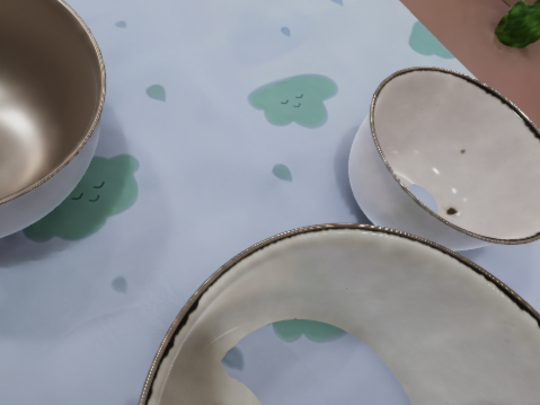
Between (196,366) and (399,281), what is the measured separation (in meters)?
0.093

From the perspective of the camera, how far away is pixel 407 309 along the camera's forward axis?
0.180m

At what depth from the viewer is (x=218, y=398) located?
0.154 metres

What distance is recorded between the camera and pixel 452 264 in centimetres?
15.6

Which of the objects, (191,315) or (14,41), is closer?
(191,315)

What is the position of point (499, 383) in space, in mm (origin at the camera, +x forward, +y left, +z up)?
(168, -87, -75)

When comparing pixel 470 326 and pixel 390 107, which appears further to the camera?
pixel 390 107

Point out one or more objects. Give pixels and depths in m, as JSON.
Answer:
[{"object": "small white enamel bowl", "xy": [433, 119], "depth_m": 0.276}]

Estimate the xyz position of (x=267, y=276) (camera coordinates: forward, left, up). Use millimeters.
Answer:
(154, 3, -32)

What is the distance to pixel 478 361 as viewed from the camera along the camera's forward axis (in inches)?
6.78

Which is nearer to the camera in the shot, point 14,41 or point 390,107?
point 14,41

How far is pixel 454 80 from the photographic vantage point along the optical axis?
0.854 ft

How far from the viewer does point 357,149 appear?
226 mm

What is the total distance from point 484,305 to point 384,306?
36 mm

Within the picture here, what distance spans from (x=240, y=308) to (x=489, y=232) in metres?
0.148

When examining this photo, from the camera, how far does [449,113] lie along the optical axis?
273 mm

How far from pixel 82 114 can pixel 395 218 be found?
0.164 m

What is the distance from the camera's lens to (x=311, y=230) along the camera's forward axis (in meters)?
0.136
